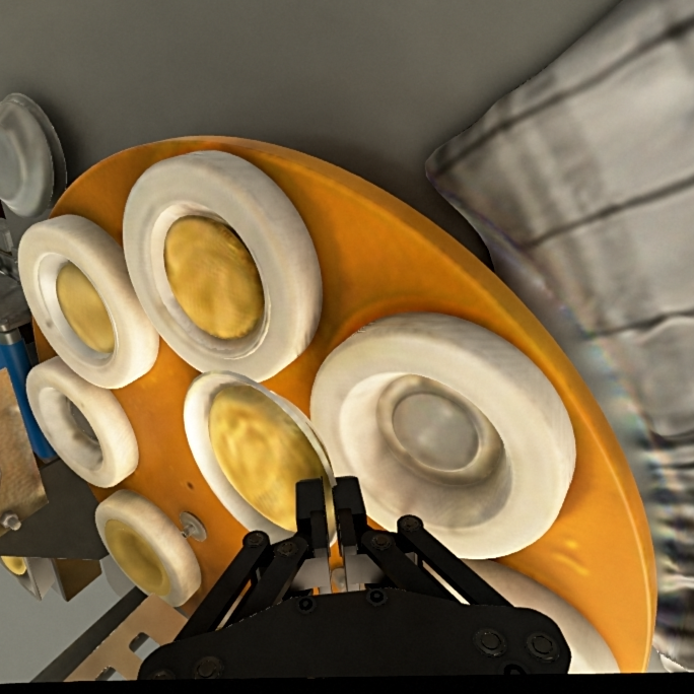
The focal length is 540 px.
1. Check the photo: how much farther is the spot at pixel 613,176 than the spot at pixel 433,565, in mm?
61 mm.
2. How far away does the spot at pixel 671,169 sit from the point where this was shot, in mm?
190 mm.
3. closer to camera: the bent metal strip located at 6,417 or the spot at pixel 134,22?
The spot at pixel 134,22.
4. How far is the spot at pixel 654,244 from where the picture was taken, in mm?
203 mm.
5. depth from camera for the spot at pixel 382,297
Answer in mm.
213 mm.
